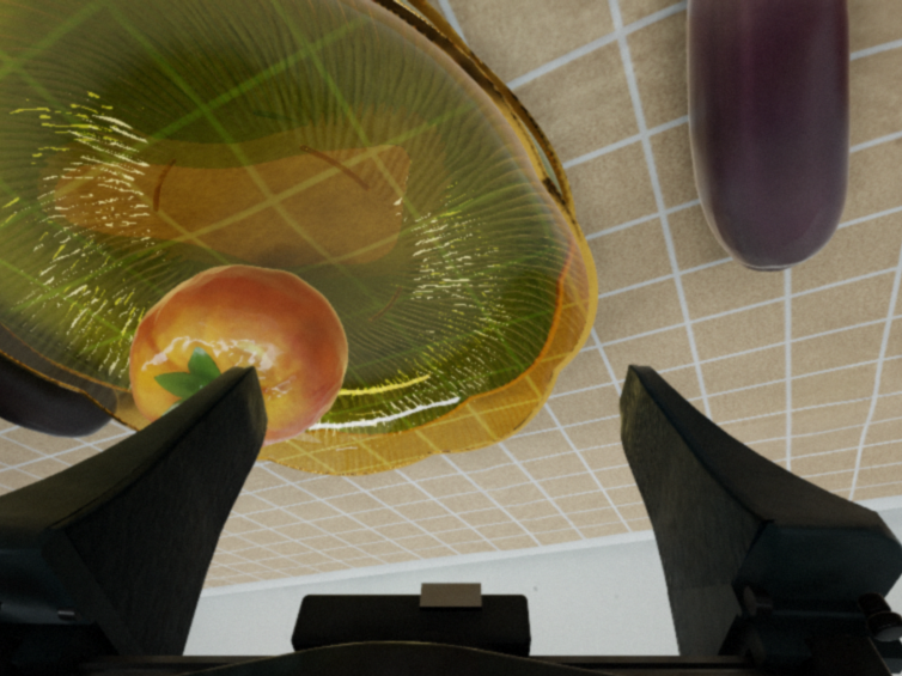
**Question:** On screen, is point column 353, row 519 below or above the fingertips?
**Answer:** below

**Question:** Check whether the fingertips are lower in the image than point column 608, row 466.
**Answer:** no

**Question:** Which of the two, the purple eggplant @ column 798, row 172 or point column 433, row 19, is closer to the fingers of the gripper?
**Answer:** point column 433, row 19

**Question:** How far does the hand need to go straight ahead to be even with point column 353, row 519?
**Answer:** around 21.4 centimeters

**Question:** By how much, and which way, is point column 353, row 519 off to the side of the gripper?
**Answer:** 10.6 centimeters left

